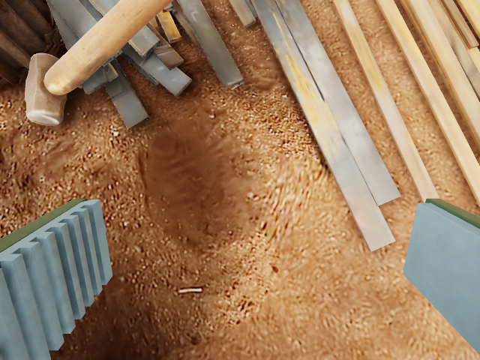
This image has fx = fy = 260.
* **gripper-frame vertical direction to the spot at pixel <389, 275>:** down
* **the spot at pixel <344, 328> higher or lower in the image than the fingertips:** lower
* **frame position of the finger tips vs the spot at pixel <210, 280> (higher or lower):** higher
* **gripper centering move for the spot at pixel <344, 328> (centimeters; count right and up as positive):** +12, -21
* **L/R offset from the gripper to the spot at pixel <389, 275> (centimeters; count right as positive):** +17
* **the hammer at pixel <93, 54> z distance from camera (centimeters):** 27
